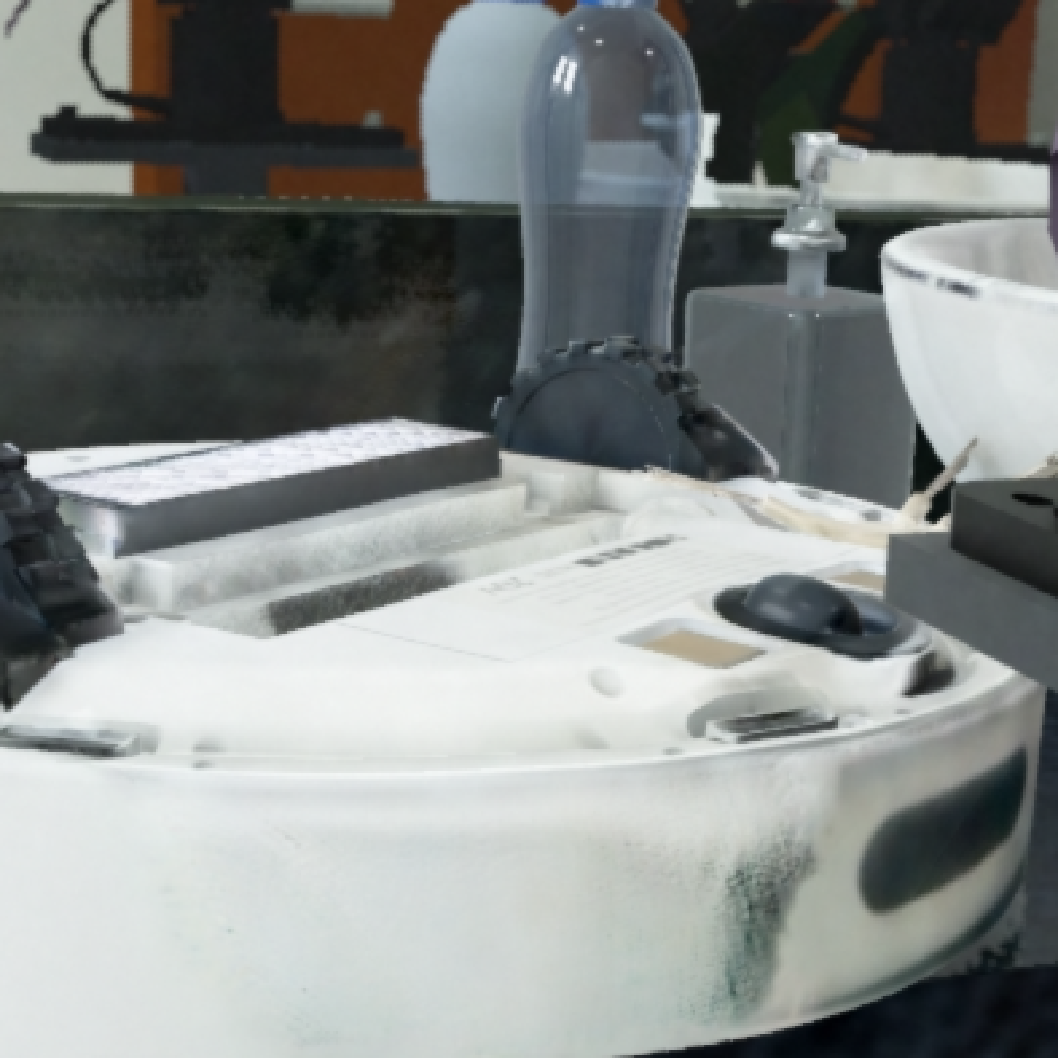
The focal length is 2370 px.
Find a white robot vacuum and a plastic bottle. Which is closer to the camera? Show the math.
White robot vacuum: pixel (200, 812), depth ≈ 44.1 cm
Plastic bottle: pixel (613, 240), depth ≈ 81.9 cm
Compare the depths: 44.1 < 81.9
Answer: white robot vacuum
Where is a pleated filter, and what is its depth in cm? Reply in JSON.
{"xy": [275, 498], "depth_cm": 59.8}
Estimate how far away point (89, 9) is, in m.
0.813
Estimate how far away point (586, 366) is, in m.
0.703
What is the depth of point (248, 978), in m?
0.452
